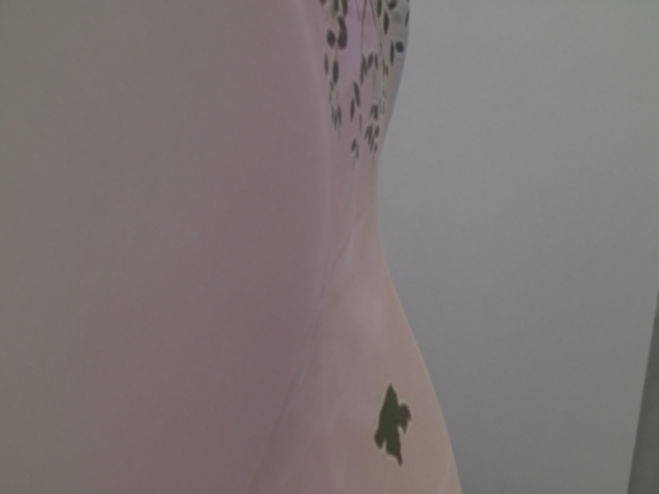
- How far off is the curtain at pixel (x=424, y=429) from whoever took this picture, in centimeters? Digits only.
= 53.9
- For this image, determine the depth of the surface at (x=362, y=340). In centimeters, please. Digits only.
= 46.4
- In this image, which is closer: the surface at (x=429, y=444) or the surface at (x=372, y=129)?
= surface at (x=372, y=129)
- How far from the surface at (x=388, y=442) is the curtain at pixel (x=424, y=429), in centimeters? Digits only.
= 6.0
